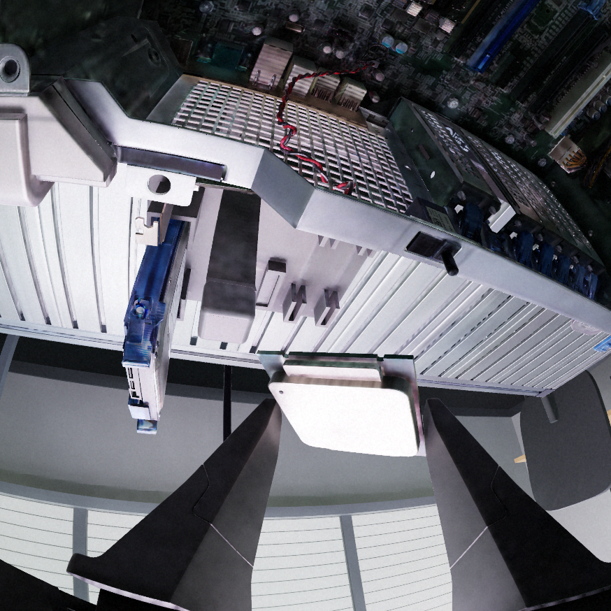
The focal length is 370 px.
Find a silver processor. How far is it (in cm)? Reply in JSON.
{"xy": [369, 420], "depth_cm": 10.8}
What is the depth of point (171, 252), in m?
0.223
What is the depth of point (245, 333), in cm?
19.6
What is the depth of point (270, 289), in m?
0.359
